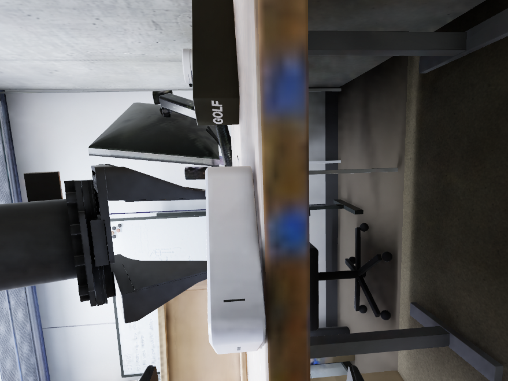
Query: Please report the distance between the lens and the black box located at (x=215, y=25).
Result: The depth is 34.8 cm.
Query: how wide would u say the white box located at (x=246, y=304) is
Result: 2.7 cm, roughly.
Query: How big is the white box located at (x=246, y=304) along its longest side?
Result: Around 10.1 cm, longest side.
